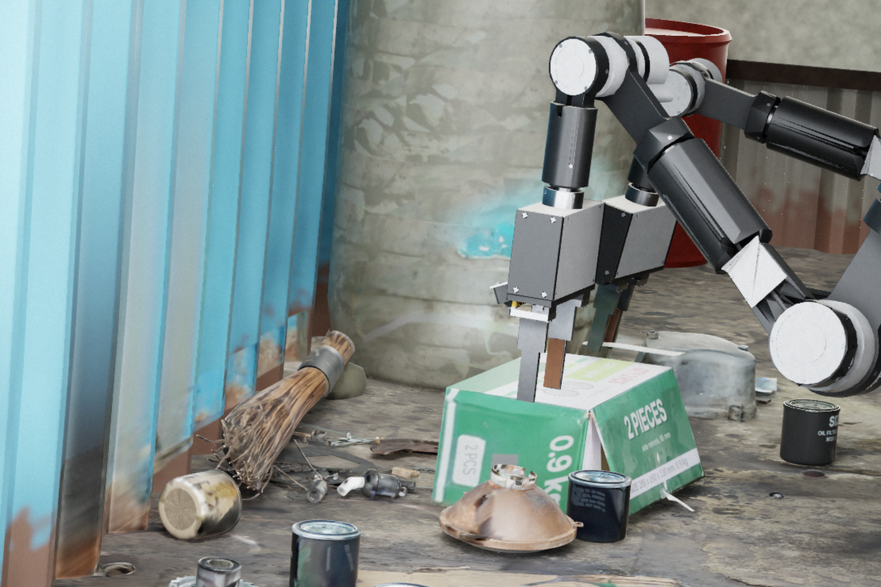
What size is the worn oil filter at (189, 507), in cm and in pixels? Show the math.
True span ≈ 8.5 cm
Endpoints: (159, 514), (241, 496)
Apparent span = sqrt((241 - 159)^2 + (514 - 496)^2) = 84 px
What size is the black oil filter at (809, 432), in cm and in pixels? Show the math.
True span ≈ 6.5 cm
Endpoints: (781, 430), (837, 434)
Apparent span = sqrt((837 - 781)^2 + (434 - 430)^2) = 56 px
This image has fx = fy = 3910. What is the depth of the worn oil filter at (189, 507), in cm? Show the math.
Depth = focal length * true span / apparent span = 3910 * 8.5 / 84 = 395.7 cm
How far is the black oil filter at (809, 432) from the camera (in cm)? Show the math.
Depth = focal length * true span / apparent span = 3910 * 6.5 / 56 = 453.8 cm
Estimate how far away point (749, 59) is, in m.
6.274
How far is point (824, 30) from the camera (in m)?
6.252
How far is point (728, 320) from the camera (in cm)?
559.4
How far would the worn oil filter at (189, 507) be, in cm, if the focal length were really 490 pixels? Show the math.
Depth = focal length * true span / apparent span = 490 * 8.5 / 84 = 49.6 cm
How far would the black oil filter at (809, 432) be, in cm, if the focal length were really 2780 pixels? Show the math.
Depth = focal length * true span / apparent span = 2780 * 6.5 / 56 = 322.7 cm
